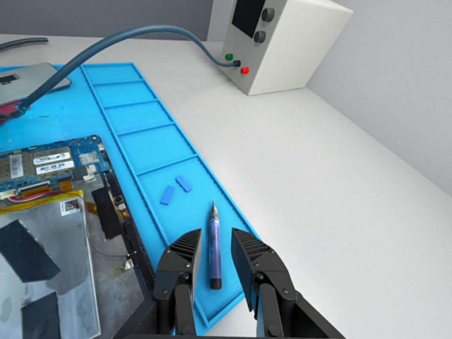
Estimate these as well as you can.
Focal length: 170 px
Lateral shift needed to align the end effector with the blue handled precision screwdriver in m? 0.002 left
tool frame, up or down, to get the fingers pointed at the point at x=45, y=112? up
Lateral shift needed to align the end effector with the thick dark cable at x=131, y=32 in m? 0.082 left
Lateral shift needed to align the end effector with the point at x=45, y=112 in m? 0.236 left
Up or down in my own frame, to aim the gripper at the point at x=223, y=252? down
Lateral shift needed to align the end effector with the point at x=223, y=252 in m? 0.009 right
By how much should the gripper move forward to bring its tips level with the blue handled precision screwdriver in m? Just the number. 0.015
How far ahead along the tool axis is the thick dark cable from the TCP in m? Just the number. 0.031
